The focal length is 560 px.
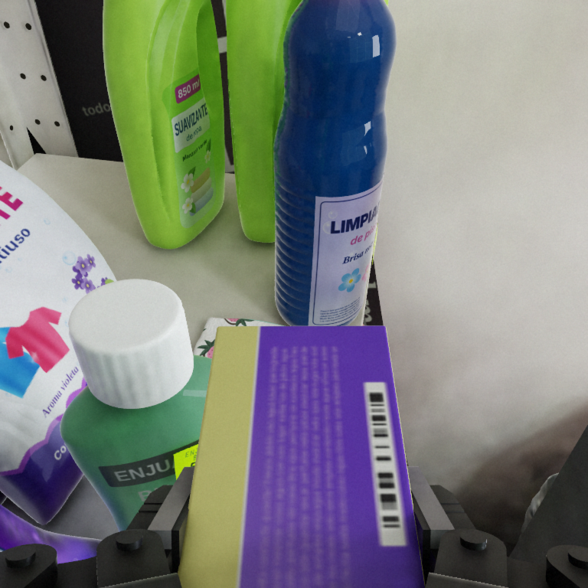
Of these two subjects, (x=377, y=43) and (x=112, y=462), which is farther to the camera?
(x=377, y=43)

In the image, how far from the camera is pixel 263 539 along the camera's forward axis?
0.12 metres

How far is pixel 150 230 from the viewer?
1.686ft

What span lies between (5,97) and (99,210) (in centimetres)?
17.9

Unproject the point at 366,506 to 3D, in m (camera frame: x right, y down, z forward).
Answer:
(0.016, 0.047, 0.124)

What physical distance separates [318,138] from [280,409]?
23.3 centimetres

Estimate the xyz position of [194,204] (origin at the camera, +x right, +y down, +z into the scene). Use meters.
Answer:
(-0.092, -0.082, 0.520)

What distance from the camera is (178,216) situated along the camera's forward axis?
0.51 metres

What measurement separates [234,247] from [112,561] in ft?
1.46

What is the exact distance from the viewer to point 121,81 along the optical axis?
0.42 m

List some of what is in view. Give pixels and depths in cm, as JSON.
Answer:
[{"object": "blue liquid bottle", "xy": [313, 195], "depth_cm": 36.2}, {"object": "green softener bottle", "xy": [151, 124], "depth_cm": 44.8}]

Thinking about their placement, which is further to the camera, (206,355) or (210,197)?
(210,197)

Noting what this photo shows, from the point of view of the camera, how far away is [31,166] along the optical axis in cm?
65.2

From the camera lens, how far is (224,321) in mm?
445

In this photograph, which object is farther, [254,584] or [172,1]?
[172,1]

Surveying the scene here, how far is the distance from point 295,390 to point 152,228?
1.292ft

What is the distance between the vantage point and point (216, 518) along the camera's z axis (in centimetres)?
12.2

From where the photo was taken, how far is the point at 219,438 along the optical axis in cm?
13.7
